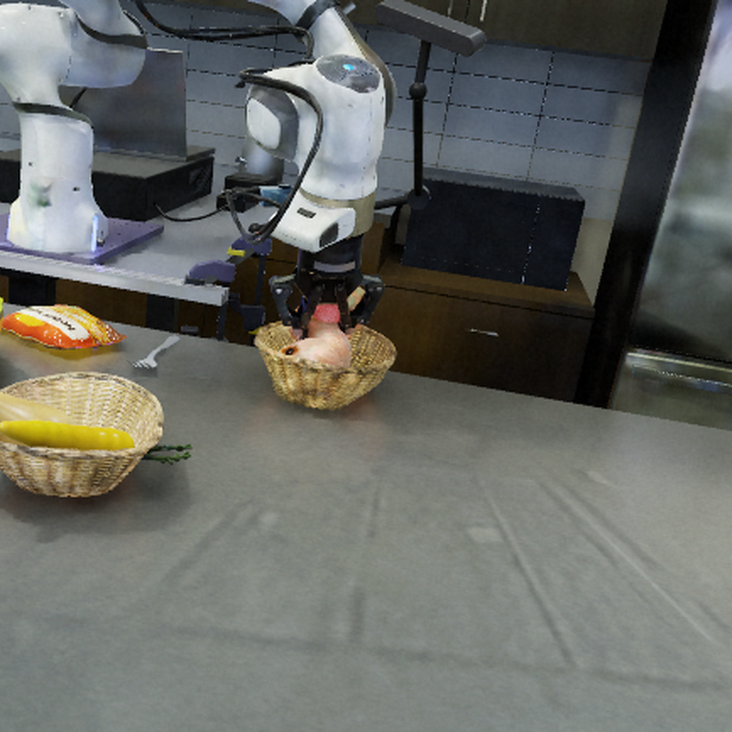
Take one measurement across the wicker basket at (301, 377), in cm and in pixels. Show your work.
True span: about 14.5 cm
Edge pixels: (265, 363), (387, 370)
Span in the image = sqrt((387 - 265)^2 + (370 - 363)^2) = 122 px
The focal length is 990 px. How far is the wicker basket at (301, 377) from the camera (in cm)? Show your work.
Depth = focal length * true span / span in the image = 990 * 14.5 / 122 = 117.7 cm
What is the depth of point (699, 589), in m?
0.862
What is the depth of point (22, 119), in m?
1.515
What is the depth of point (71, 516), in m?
0.851
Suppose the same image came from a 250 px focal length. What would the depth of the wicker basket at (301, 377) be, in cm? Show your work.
Depth = focal length * true span / span in the image = 250 * 14.5 / 122 = 29.7 cm
